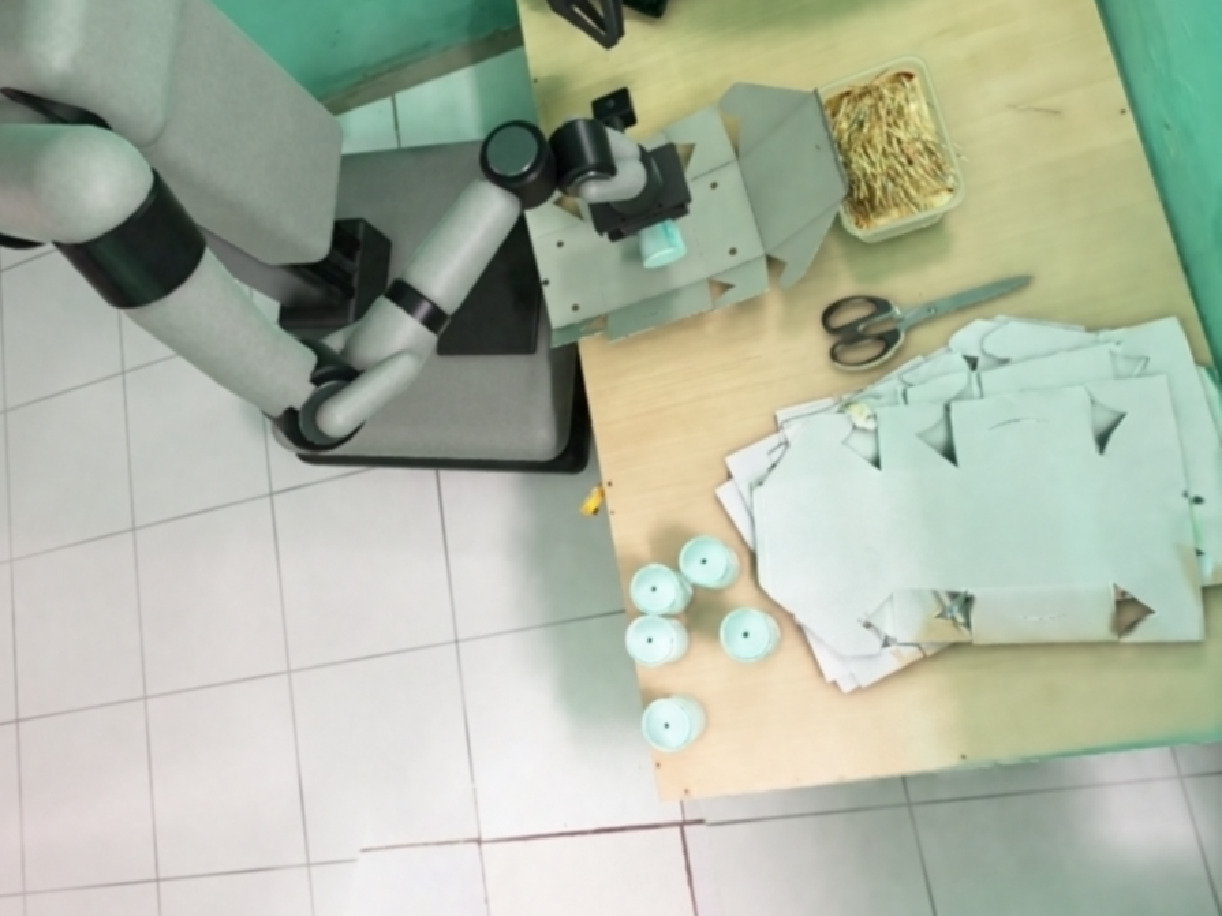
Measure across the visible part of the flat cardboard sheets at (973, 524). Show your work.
True span ≈ 24.4 cm
Edge pixels: (960, 400), (986, 644)
Span in pixels = sqrt((986 - 960)^2 + (644 - 400)^2) = 245 px
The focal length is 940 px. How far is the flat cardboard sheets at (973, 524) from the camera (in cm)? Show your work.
Depth = focal length * true span / span in pixels = 940 * 24.4 / 245 = 93.6 cm
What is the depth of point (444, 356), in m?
1.320
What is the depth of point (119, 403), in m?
1.787
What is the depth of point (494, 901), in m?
1.384
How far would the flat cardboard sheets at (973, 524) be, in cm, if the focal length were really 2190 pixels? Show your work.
Depth = focal length * true span / span in pixels = 2190 * 24.4 / 245 = 218.1 cm
